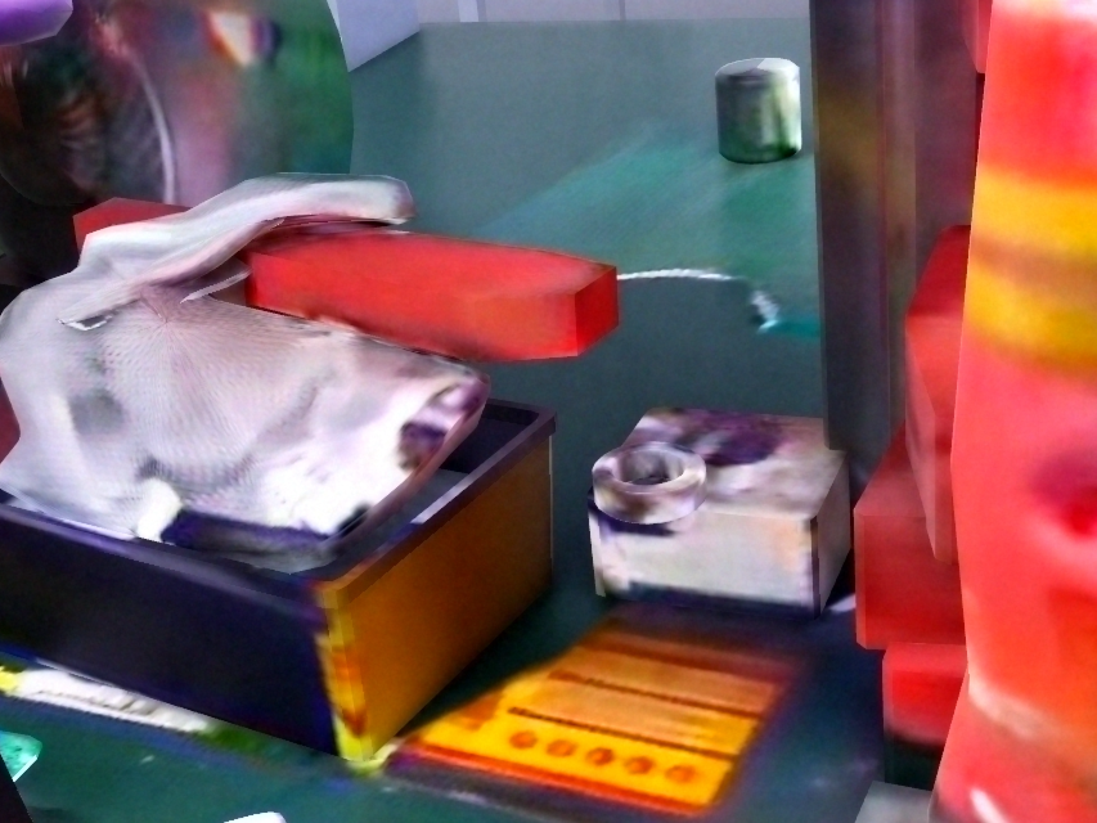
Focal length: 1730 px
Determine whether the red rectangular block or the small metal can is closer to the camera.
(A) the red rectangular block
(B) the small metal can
(A)
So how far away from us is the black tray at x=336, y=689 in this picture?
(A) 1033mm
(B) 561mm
(B)
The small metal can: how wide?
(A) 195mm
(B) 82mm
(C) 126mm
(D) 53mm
(D)
